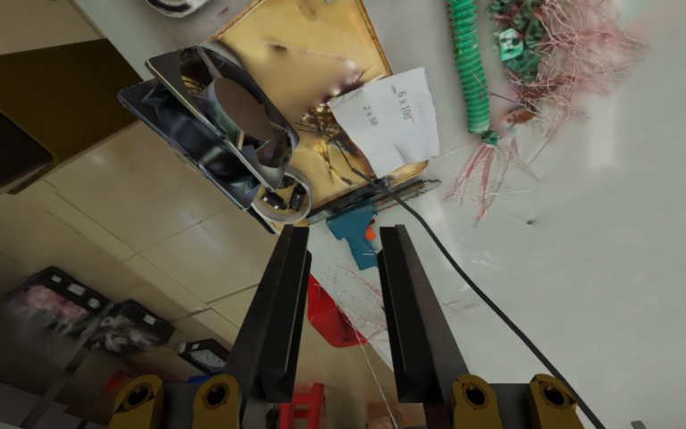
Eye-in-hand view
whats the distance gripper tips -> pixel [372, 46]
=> Distance is 219 millimetres.
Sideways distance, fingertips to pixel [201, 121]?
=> 102 millimetres left, approximately.
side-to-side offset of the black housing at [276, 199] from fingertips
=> It comes to 89 millimetres left.
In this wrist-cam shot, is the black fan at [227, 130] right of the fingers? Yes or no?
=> No
